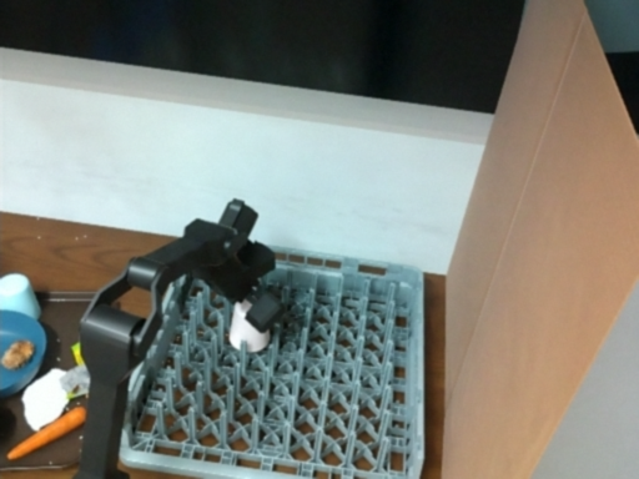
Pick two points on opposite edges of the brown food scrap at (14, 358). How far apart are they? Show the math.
True size ≈ 5.9 cm
Endpoints: (7, 368), (28, 341)
Size in the image = √((28 − 7)² + (368 − 341)²) = 34 px
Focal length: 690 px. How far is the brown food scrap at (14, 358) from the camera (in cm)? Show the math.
Distance from the camera = focal length × true size / size in the image = 690 × 5.9 / 34 = 119.7 cm
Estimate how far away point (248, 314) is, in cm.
115.9
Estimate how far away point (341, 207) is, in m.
1.500
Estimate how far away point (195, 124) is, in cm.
141.2
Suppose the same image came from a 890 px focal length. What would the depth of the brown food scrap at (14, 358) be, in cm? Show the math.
Distance from the camera = focal length × true size / size in the image = 890 × 5.9 / 34 = 154.4 cm
